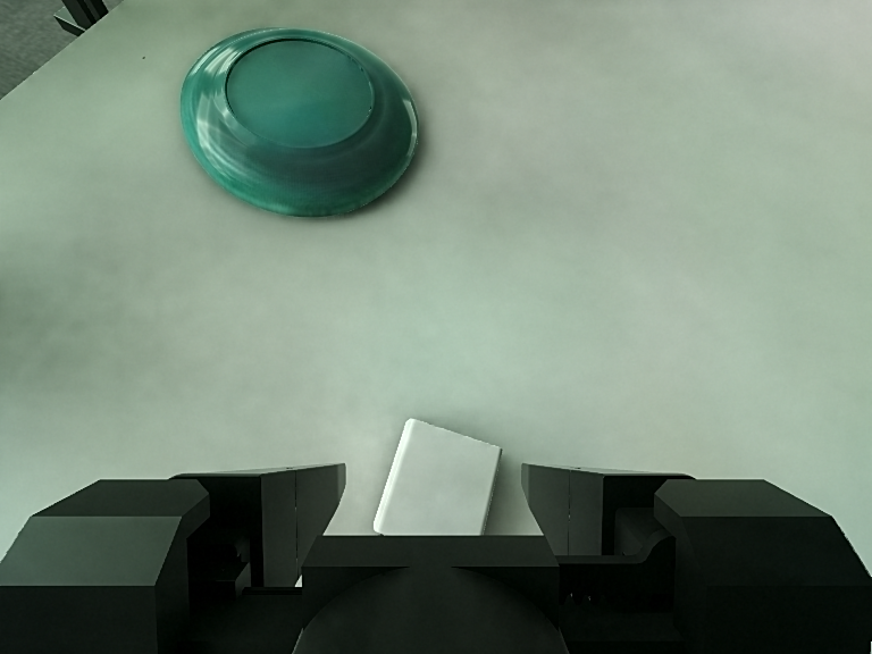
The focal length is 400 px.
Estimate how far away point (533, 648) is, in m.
0.062
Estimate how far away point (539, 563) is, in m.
0.075
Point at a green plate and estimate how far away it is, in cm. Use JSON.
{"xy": [265, 99], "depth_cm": 28.1}
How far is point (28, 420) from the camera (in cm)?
22.0
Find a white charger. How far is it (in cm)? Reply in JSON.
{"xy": [437, 459], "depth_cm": 22.5}
